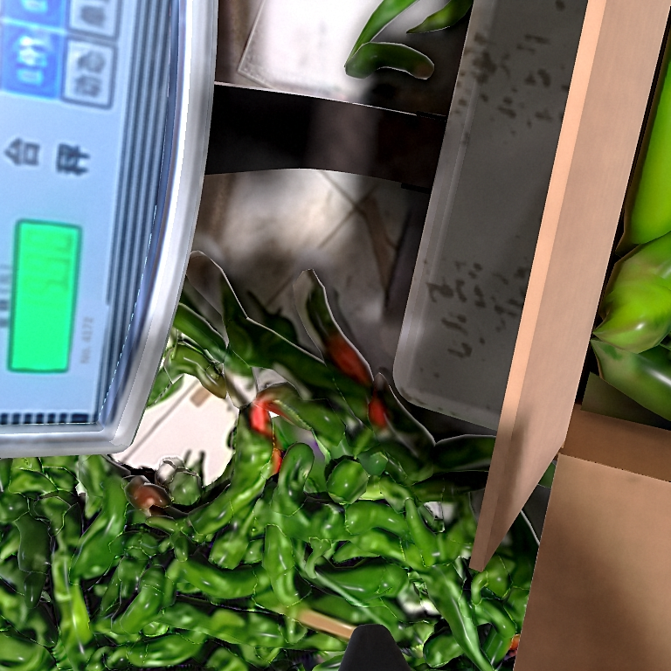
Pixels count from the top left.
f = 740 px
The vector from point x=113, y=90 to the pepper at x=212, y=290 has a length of 14 in.
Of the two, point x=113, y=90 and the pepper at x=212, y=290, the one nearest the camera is point x=113, y=90.
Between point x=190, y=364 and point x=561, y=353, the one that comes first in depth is point x=561, y=353.
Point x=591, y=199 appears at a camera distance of 6 in.
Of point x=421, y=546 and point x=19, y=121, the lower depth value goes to point x=19, y=121.
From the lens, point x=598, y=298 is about 9 in away.
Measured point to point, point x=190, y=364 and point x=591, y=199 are 19 in apart.
